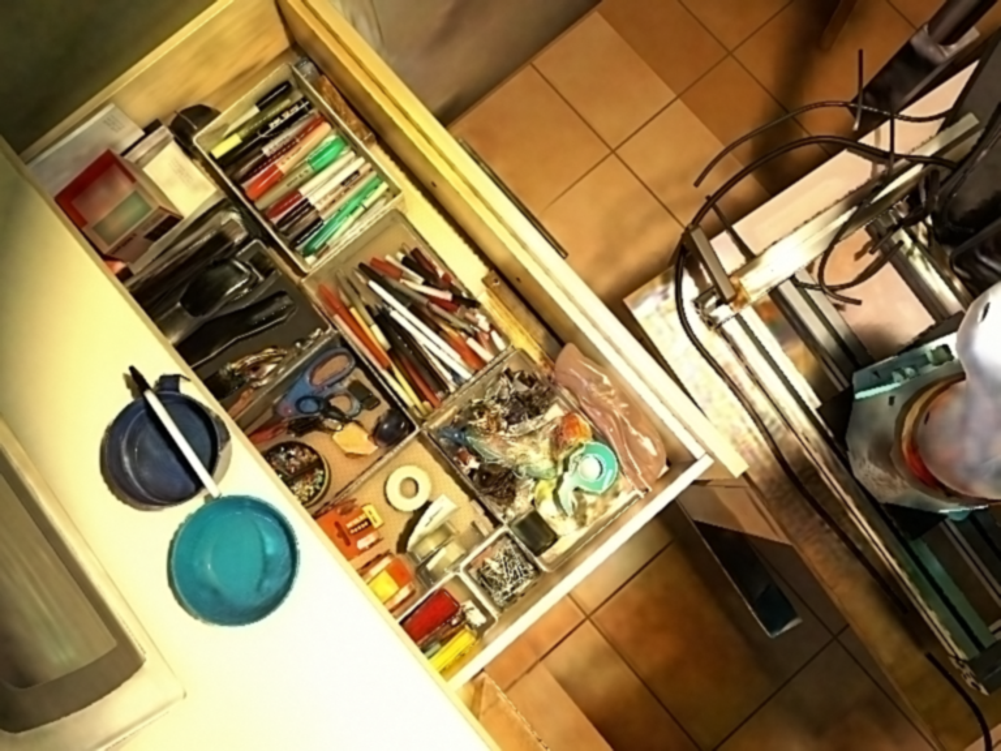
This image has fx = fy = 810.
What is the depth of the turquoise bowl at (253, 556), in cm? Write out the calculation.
True size ≈ 11.5 cm
Edges: (188, 607), (281, 513)
Apparent size = √((281 − 188)² + (607 − 513)²) = 132 px
Distance = focal length × true size / apparent size = 810 × 11.5 / 132 = 70.6 cm
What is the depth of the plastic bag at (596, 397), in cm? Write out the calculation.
True size ≈ 17.8 cm
Edges: (560, 351), (658, 475)
Apparent size = √((658 − 560)² + (475 − 351)²) = 158 px
Distance = focal length × true size / apparent size = 810 × 17.8 / 158 = 91.3 cm
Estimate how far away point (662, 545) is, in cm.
168.5
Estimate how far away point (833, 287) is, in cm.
91.1
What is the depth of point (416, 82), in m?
1.561
